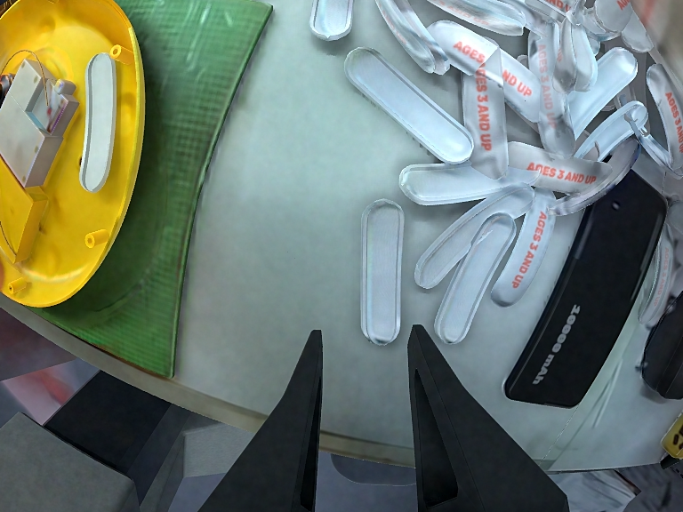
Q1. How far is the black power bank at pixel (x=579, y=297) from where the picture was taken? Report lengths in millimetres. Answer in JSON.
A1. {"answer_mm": 165}

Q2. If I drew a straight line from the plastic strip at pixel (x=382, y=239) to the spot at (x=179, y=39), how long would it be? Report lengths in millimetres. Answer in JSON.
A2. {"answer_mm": 149}

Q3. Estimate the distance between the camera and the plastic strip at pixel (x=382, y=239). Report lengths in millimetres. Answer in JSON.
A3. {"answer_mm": 163}

